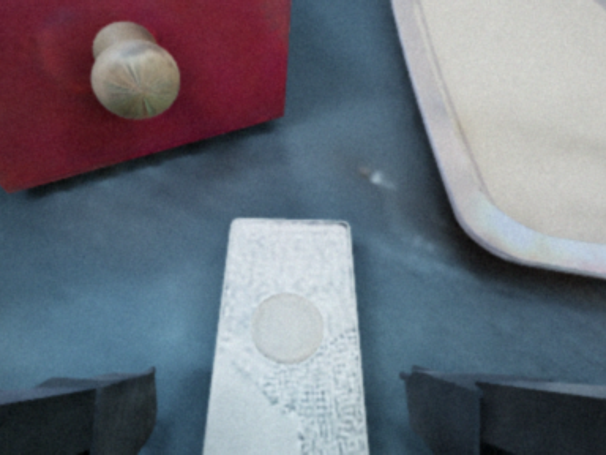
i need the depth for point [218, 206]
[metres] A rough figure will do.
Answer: about 0.15 m
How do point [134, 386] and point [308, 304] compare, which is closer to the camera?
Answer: point [134, 386]
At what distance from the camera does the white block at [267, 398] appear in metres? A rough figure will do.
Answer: about 0.09 m
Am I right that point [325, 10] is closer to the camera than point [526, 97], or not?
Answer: no
